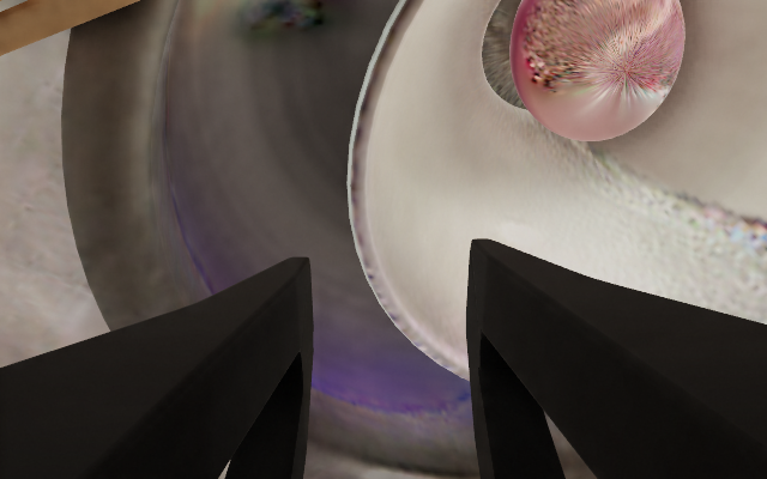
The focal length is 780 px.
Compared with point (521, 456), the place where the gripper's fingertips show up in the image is higher.
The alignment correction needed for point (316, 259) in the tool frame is 20 mm left and 53 mm down.
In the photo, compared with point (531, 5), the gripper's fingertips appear lower.
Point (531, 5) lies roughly 100 mm from the fingertips.
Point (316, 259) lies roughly 118 mm from the fingertips.
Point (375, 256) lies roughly 43 mm from the fingertips.
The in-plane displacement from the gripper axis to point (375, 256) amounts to 2 mm left and 17 mm down.
